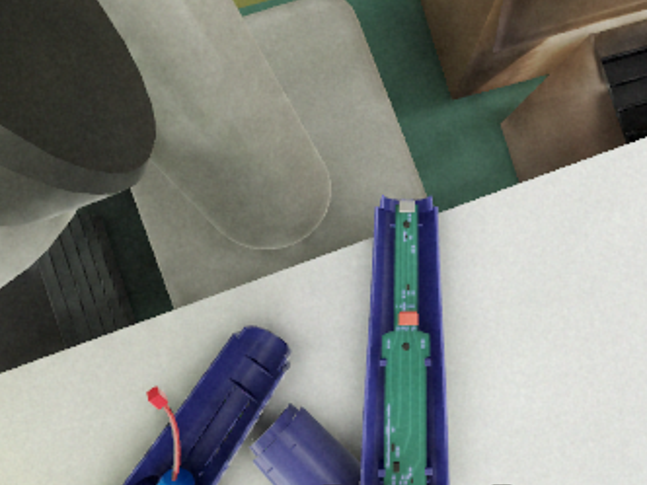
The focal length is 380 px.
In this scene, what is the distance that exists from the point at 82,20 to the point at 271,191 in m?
0.348

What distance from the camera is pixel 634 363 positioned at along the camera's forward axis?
0.563 feet

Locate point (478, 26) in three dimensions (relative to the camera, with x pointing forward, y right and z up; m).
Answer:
(0.566, 0.270, 0.372)

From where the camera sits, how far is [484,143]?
34.46 inches

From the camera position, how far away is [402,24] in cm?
91.0

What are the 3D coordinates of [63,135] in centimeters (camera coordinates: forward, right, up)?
(12.2, -6.4, 3.0)

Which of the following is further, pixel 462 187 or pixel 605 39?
pixel 462 187

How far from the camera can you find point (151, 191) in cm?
73.4

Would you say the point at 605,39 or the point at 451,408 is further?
the point at 605,39

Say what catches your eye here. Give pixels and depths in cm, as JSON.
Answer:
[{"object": "purple shell", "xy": [410, 382], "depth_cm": 17.7}]

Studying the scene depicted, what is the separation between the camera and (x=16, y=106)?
0.111 metres

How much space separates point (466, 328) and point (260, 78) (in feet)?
1.167

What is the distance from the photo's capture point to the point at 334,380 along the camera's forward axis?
0.202 m

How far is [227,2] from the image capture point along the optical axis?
0.385m

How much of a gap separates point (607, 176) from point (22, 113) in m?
0.231

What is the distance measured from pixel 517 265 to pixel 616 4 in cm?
59.4

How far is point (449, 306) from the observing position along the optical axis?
190 mm

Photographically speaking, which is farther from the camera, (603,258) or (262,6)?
(262,6)
